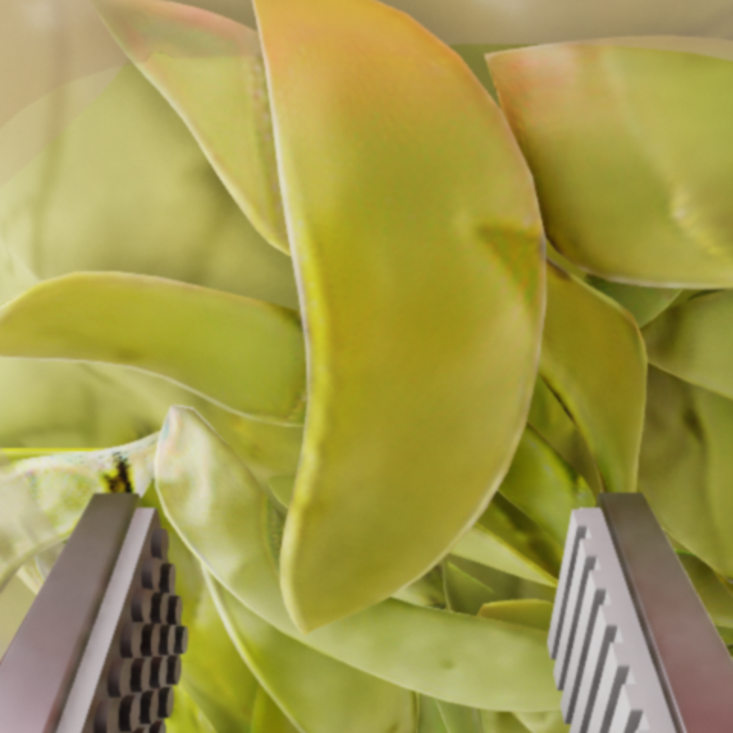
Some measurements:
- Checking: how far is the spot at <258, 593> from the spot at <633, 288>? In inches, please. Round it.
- 3 inches
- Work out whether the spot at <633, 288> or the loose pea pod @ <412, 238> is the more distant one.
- the spot at <633, 288>
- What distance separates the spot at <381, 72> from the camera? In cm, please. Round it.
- 8 centimetres
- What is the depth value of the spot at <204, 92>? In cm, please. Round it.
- 9 centimetres
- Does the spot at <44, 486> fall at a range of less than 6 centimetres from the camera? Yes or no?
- no
